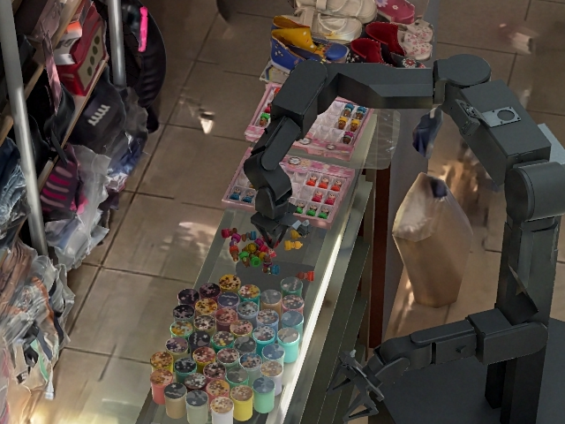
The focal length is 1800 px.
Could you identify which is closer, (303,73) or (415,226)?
(303,73)

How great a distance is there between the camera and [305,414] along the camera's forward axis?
14.678 feet

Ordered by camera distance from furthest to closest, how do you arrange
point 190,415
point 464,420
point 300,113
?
point 464,420 > point 300,113 > point 190,415

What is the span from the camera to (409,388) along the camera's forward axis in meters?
4.849

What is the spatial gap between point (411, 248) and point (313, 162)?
70.2 cm

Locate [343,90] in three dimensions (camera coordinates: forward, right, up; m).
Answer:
(4.275, 0.146, 0.289)

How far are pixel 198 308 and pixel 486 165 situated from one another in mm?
733

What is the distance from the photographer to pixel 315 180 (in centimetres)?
440.8

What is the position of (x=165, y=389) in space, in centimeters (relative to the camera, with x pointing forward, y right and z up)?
(382.4, -24.9, -37.6)

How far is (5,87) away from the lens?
16.027 ft

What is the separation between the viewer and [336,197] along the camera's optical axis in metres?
4.377

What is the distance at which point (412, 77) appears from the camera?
4.222m

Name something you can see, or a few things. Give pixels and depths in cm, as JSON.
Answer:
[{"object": "beige bag", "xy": [433, 278], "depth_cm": 524.4}, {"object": "yellow pot", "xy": [240, 410], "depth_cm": 381.8}]

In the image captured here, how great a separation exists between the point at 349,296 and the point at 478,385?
43.4cm

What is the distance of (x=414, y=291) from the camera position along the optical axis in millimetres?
5383

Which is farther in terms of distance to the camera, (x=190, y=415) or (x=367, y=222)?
(x=367, y=222)

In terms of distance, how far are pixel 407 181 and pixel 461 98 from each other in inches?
45.44

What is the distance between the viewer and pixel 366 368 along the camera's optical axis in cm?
407.2
